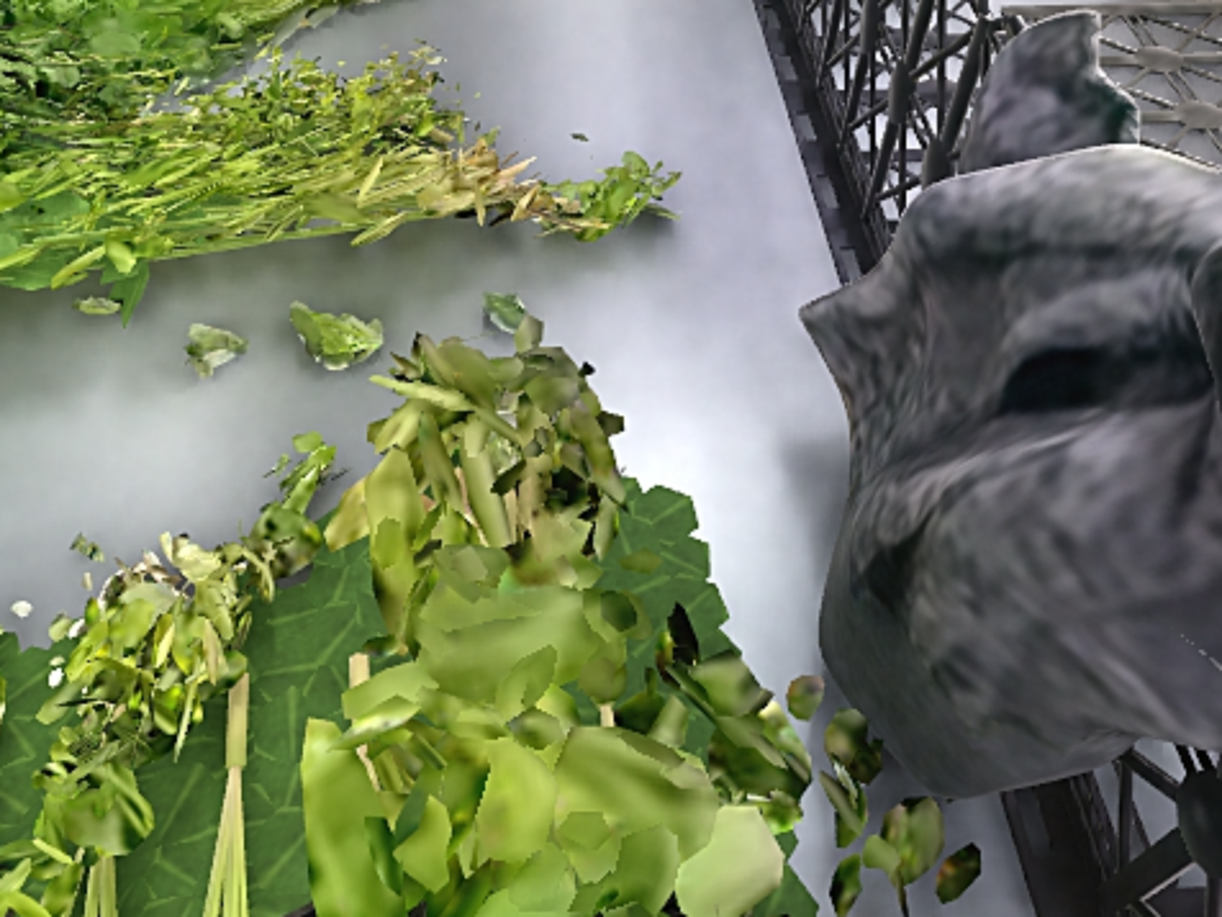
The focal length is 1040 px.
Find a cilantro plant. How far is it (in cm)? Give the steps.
Position in the image: (545, 607)
Opposite edges: (305, 817), (684, 727)
Size in pixels = sqrt((684 - 305)^2 + (817 - 727)^2) = 390 px
True size: about 5.6 cm
Distance = focal length * true size / size in pixels = 1040 * 5.6 / 390 = 14.9 cm
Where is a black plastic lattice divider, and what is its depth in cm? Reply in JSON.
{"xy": [815, 96], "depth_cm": 45.6}
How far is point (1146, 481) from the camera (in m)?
0.17
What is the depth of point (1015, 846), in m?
0.26
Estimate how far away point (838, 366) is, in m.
0.31
